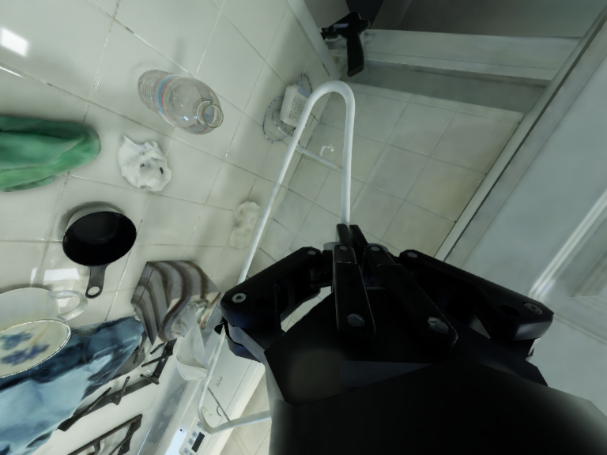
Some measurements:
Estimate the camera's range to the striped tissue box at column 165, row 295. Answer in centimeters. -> 41.6
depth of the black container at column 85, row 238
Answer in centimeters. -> 36.6
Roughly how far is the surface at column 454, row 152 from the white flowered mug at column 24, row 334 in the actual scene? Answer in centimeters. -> 84.2
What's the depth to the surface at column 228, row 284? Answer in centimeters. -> 70.9
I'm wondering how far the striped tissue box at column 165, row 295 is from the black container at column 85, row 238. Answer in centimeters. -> 16.1
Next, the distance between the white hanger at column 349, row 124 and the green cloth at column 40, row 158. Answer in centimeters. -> 37.1
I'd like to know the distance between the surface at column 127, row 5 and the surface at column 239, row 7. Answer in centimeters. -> 17.5
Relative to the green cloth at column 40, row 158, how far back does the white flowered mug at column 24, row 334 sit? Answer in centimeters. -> 7.1
